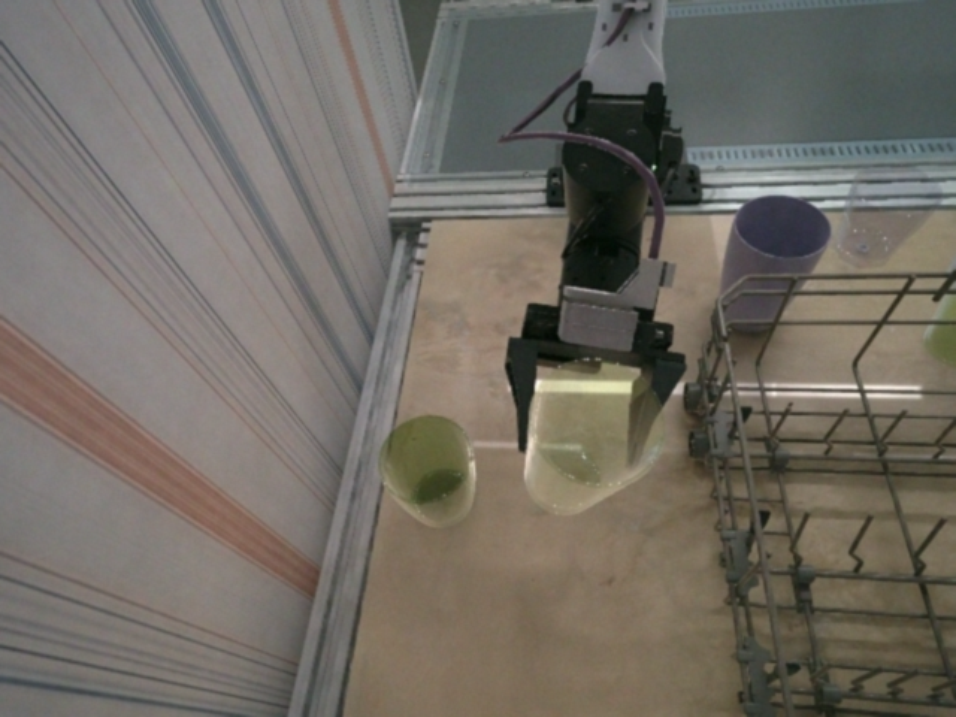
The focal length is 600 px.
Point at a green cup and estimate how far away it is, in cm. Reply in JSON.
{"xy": [589, 445], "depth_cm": 47.6}
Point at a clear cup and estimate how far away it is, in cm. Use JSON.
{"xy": [882, 202], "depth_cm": 67.6}
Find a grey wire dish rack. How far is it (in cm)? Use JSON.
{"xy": [705, 448], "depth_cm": 55.0}
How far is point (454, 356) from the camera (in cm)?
67.7
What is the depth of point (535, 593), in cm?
52.4
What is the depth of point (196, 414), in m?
0.41
